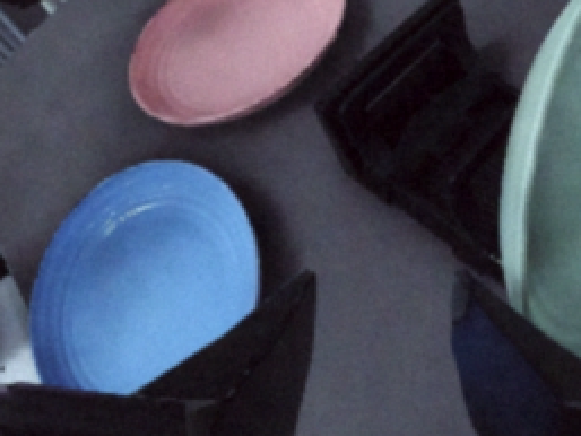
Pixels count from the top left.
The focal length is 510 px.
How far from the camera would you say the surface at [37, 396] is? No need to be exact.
2 inches
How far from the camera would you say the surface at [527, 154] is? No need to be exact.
5 inches
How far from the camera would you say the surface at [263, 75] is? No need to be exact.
16 inches
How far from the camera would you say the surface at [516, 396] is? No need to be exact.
3 inches
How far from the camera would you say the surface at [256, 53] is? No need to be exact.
16 inches
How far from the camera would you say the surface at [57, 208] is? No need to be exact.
17 inches
